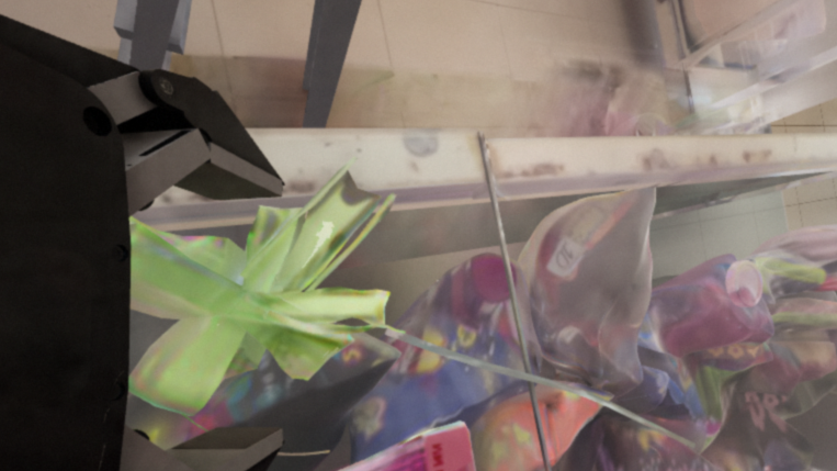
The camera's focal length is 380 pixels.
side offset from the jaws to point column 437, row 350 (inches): 2.4 right
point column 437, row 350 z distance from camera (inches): 7.8
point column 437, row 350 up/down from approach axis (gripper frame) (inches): 0.9 down
